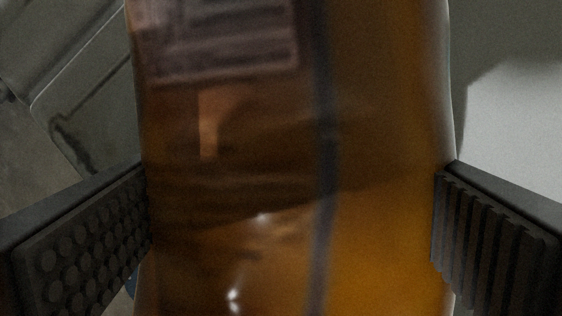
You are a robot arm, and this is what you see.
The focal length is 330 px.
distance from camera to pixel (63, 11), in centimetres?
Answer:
18.6 cm
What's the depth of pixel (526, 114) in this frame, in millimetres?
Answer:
153 mm
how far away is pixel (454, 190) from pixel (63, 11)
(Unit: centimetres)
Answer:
21.6 cm
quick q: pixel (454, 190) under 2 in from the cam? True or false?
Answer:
false
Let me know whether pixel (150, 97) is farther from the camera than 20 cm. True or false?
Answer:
false
